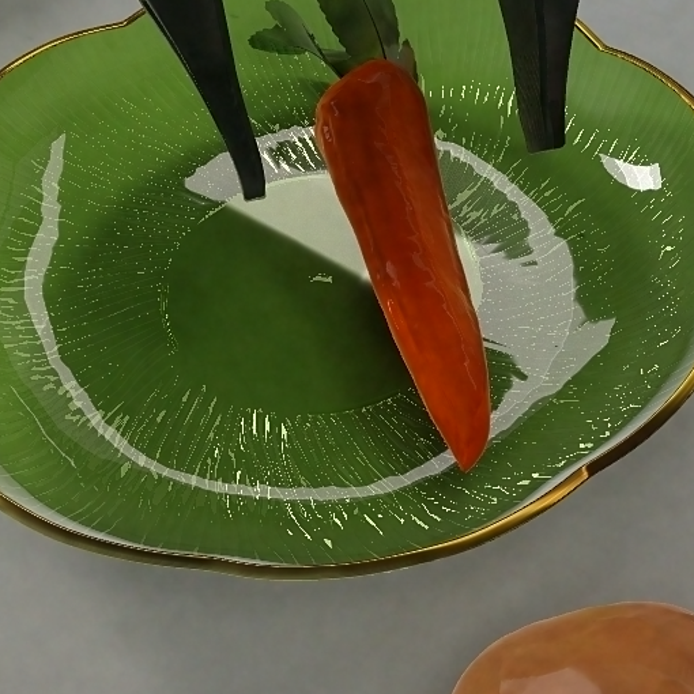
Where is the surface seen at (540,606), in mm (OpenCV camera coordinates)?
(50, 66, 257)

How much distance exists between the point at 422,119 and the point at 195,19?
0.083m

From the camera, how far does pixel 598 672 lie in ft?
0.625

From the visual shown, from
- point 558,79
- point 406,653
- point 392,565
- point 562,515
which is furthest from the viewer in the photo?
point 558,79

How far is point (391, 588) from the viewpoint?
263 millimetres

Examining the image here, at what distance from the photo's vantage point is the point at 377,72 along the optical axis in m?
0.324

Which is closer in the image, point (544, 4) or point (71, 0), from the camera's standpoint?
point (544, 4)

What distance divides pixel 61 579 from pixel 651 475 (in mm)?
163

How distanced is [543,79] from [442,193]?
1.88 inches

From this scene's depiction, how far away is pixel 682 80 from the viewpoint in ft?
1.263

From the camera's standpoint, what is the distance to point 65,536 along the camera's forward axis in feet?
0.761

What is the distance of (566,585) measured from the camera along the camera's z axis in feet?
0.852

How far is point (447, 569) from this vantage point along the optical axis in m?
0.265

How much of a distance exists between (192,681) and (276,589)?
0.031 metres

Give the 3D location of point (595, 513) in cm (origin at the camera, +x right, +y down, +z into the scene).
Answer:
(6.7, 4.5, 27.2)

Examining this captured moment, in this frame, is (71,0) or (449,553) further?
(71,0)

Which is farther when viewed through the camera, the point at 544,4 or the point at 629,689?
the point at 544,4

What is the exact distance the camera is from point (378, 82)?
0.321 meters

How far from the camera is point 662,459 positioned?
28.1 centimetres

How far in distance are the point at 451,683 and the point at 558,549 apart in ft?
0.154

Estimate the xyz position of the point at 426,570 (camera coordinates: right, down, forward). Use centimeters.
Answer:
(2.1, 5.9, 26.5)

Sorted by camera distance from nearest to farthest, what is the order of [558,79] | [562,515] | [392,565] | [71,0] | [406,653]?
[392,565]
[406,653]
[562,515]
[558,79]
[71,0]

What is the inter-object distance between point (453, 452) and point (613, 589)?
0.054 m
